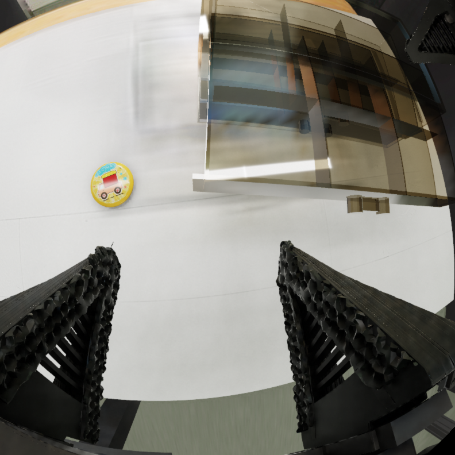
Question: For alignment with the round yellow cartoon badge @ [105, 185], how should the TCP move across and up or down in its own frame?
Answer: Left: 8 cm, down: 2 cm.

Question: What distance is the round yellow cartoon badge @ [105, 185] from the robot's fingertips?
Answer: 14 cm.

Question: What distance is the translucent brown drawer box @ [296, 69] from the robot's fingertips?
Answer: 16 cm.

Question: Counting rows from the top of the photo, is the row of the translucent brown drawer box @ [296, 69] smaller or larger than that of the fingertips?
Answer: Smaller.

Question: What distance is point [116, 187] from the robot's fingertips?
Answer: 14 cm.

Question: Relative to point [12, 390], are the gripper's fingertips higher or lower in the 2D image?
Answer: Higher.

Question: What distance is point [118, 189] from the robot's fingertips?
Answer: 13 cm.

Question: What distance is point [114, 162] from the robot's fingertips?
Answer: 15 cm.

